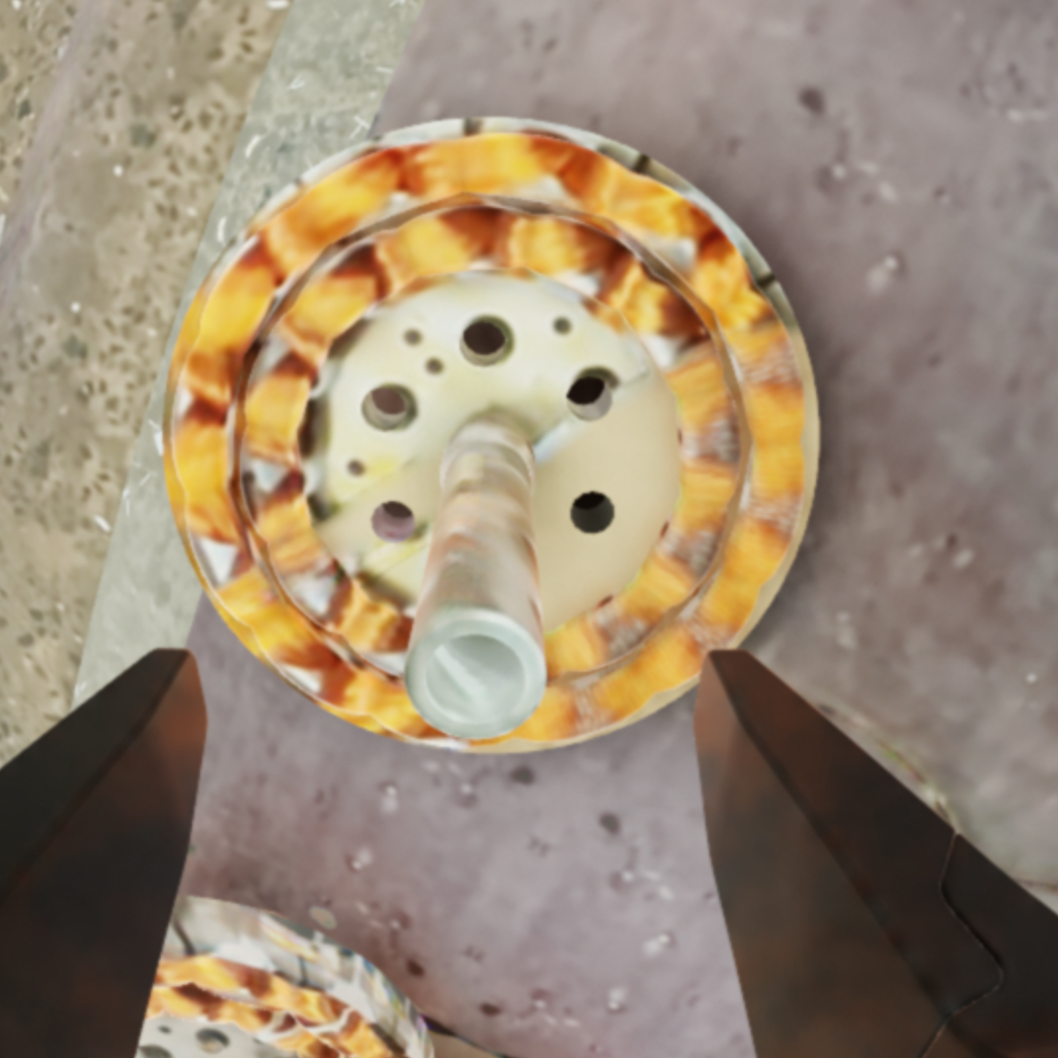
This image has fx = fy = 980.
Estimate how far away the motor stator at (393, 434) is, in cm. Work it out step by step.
Actual size ~ 12.1 cm
Edge pixels: (162, 434), (817, 434)
Size in the image = 817 - 162 = 655 px
Distance = focal length * actual size / size in the image = 980 * 12.1 / 655 = 18.1 cm
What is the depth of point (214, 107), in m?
1.16
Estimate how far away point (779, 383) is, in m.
0.17
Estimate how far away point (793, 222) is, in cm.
18.2
